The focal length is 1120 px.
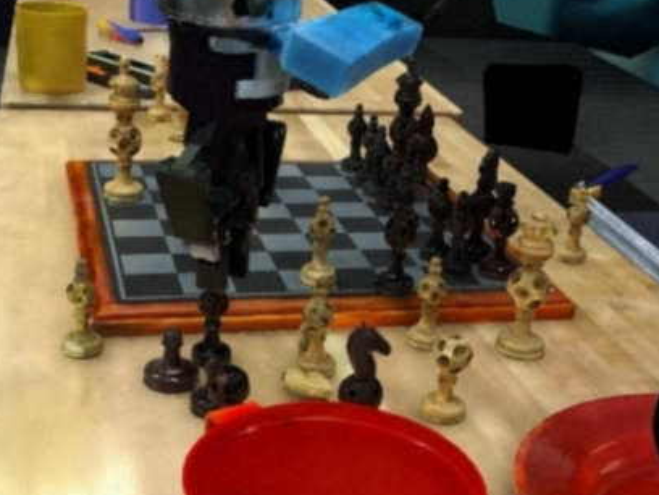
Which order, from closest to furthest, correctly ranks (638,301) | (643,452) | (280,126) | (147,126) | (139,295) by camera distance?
(643,452)
(280,126)
(139,295)
(638,301)
(147,126)

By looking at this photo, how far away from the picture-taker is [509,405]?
751 millimetres

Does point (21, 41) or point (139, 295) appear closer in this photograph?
point (139, 295)

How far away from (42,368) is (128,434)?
104mm

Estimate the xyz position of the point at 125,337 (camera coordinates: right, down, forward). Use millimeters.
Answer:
(-146, 64, 799)

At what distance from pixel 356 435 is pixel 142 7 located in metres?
1.44

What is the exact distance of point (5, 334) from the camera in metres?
0.79

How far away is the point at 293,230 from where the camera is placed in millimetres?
974

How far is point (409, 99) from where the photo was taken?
108.9 centimetres

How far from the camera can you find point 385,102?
151.8 cm

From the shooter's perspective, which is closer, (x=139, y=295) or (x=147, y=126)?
(x=139, y=295)

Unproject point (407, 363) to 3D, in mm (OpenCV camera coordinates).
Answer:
(56, 82, 797)

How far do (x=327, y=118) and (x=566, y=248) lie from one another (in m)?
0.49

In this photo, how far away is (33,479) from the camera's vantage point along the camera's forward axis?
62.3 cm

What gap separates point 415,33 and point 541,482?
29.1 centimetres

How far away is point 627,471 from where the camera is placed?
678 millimetres

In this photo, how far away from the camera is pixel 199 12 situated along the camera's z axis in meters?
0.65

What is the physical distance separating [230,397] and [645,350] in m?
0.35

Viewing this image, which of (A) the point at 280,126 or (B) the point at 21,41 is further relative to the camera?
(B) the point at 21,41

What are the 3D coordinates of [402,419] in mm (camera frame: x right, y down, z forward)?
(37, 86, 558)

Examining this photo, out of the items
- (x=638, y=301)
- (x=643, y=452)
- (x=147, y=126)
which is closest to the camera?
(x=643, y=452)

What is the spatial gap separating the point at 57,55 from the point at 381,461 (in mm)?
955

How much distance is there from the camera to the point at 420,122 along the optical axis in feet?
3.48
